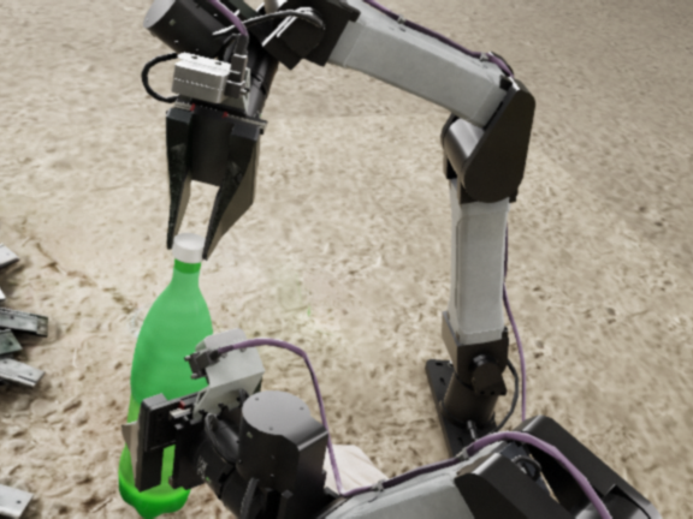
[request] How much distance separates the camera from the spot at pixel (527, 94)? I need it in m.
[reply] 0.96m or so.
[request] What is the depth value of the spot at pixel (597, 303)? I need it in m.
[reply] Its depth is about 1.56m.
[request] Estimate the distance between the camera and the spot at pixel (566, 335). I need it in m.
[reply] I'd say 1.47m.
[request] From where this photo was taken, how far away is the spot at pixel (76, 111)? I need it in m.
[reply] I'd say 1.74m.
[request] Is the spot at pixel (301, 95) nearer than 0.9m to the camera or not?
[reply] No
